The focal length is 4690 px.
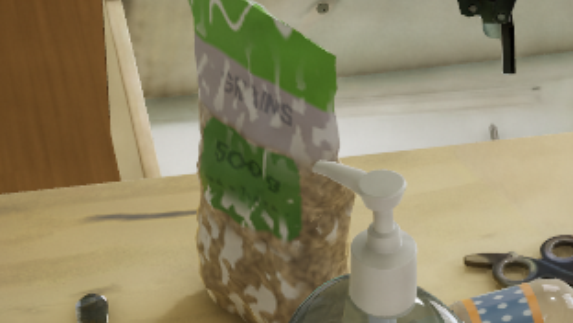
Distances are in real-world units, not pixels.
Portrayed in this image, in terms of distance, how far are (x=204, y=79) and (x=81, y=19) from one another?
190.6cm

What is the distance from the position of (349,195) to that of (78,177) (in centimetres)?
171.1

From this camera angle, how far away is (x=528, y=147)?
2845 mm

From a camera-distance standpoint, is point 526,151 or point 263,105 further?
point 526,151

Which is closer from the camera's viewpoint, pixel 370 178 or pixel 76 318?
pixel 370 178

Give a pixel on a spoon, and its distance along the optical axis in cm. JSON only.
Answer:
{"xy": [96, 312], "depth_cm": 272.1}

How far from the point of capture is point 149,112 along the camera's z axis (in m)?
3.22

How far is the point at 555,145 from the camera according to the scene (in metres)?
2.85

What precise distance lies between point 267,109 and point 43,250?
0.717 feet

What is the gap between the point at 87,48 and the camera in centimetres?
451.6

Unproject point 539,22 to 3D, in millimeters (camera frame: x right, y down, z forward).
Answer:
(175, -96, 3246)

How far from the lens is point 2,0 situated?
4586 mm

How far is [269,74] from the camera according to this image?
2.61m

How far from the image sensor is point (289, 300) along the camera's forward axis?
267.2cm

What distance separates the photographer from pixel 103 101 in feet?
14.58

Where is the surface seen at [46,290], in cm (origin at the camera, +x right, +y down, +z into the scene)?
(-14.0, 7.6, 274.6)

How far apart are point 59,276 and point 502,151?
288mm
